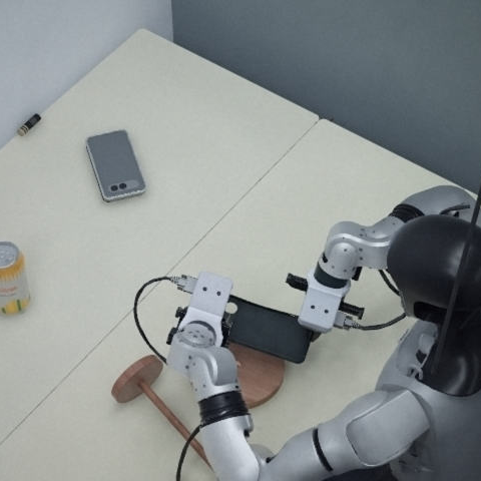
object width the grey phone at pixel <111, 179> (m) ... 0.08
